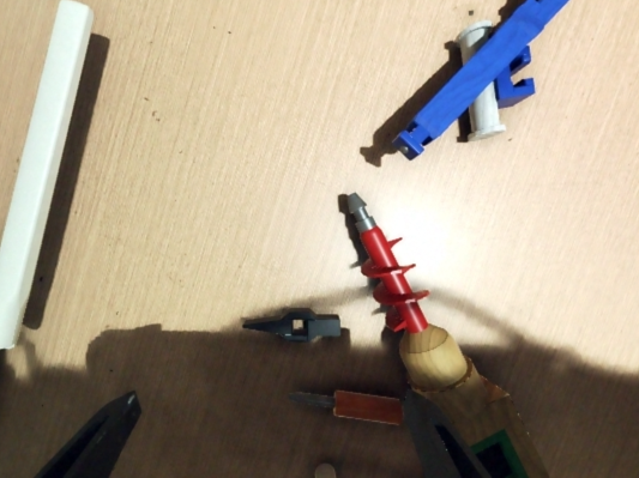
How far must the end effector move forward until its tips are level with the dark pointed bar at pixel (315, 324)?
=> 4.5 cm or so.
What's the approach distance from the fingertips to the light wooden block at pixel (484, 427)?
=> 0.9 cm along the approach axis.
In the robot's wrist image, does the tool tip move up or down to aim at the light wooden block at pixel (484, 427)?
=> Go down to aim at the light wooden block at pixel (484, 427).
Robot hand: nearer to the spot at pixel (76, 29) or to the orange handle at pixel (348, 400)?
=> Looks like the orange handle at pixel (348, 400).
Along the gripper's forward direction, how far do the fingertips have left to the spot at pixel (221, 161)?
=> 8.4 cm in the pointing direction.
Lateral offset, tool tip to the spot at pixel (180, 343)?
=> About 5.7 cm to the left, I think.
Along the hand's up/down axis, how far is the spot at pixel (221, 161) from the gripper's pointing line?
=> About 7.3 cm up.
